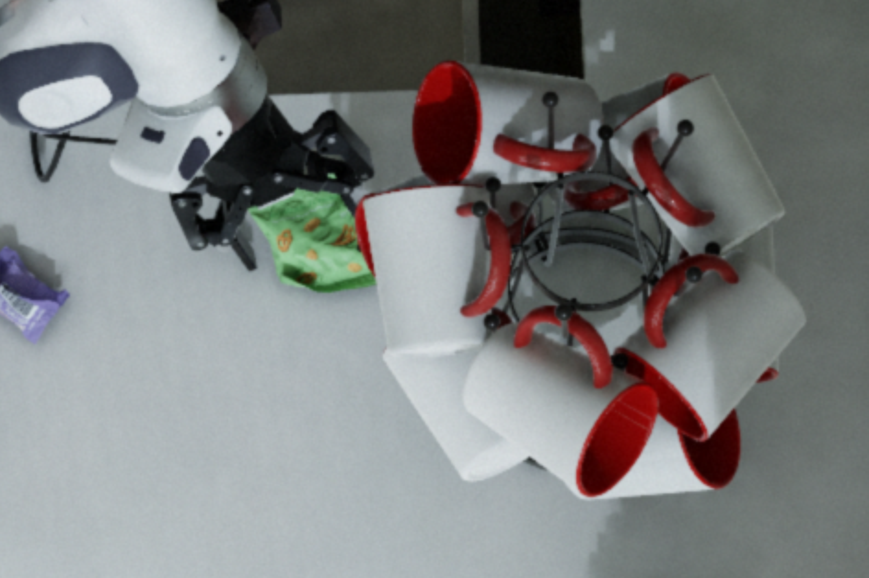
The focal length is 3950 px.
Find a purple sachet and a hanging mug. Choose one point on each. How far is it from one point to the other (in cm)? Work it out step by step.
Purple sachet: pixel (11, 288), depth ≈ 303.4 cm
Hanging mug: pixel (604, 437), depth ≈ 275.4 cm
Difference in the image plane ≈ 43.6 cm
Depth difference = 303.4 - 275.4 = 28.0 cm
Straight-line distance = √(difference in the image plane² + depth difference²) = √(43.6² + 28.0²) = 51.8 cm
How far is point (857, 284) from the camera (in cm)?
300.2
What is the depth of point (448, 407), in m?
2.835
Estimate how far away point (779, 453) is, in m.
2.971
